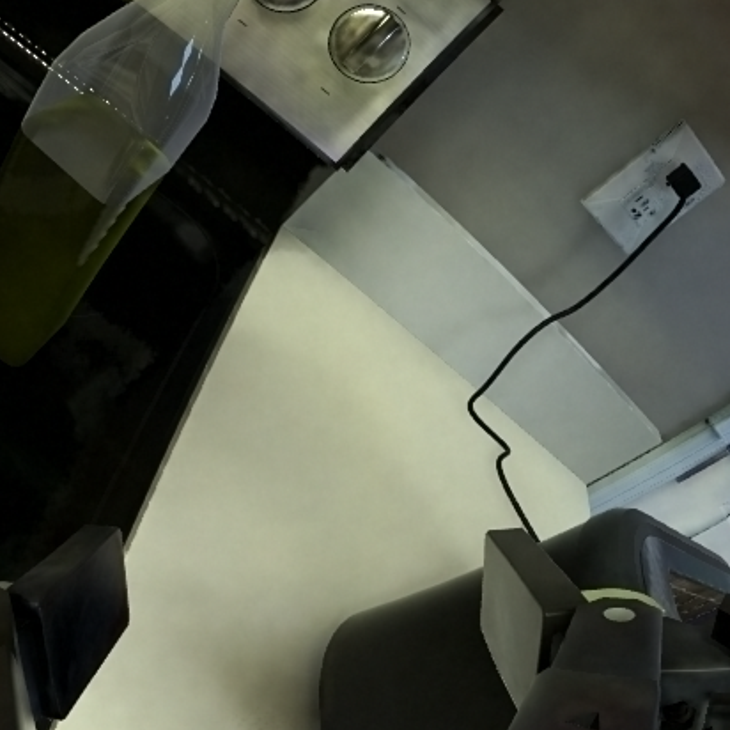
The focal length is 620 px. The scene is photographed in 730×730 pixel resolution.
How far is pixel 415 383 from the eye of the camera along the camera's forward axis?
57.3cm

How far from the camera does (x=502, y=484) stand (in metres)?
0.580

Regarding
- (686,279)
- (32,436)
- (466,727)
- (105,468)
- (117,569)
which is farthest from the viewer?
(686,279)

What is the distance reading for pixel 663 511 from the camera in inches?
30.22

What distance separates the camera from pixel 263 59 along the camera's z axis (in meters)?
0.360

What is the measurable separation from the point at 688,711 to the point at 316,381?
16.41 inches

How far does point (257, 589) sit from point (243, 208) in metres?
0.301

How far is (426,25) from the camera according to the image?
0.359 m

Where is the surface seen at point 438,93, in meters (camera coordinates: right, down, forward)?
(0.063, -0.228, 0.488)

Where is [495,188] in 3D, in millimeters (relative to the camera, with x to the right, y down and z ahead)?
(118, -158, 538)

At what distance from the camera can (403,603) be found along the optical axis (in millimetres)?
322

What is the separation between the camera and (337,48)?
352mm

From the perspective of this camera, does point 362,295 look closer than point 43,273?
No

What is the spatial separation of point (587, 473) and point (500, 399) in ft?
0.554

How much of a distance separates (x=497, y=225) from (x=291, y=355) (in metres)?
0.235

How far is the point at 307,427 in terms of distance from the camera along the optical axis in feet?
1.432

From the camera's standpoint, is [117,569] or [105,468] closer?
[117,569]
